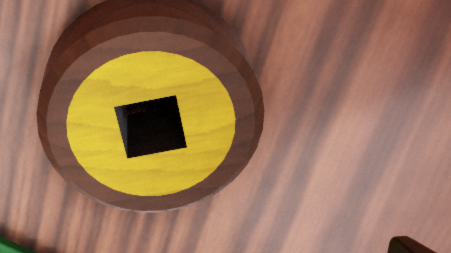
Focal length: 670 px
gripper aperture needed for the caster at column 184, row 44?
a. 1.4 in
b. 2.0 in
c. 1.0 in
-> b. 2.0 in
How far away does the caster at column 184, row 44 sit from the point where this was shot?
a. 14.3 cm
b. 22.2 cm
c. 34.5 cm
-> a. 14.3 cm
